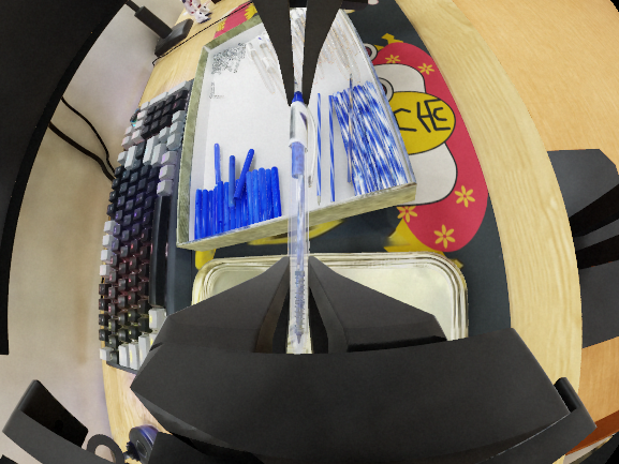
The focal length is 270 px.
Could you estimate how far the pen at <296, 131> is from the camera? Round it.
~5 inches
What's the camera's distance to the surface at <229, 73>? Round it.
~12 inches
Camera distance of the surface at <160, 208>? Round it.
~10 inches
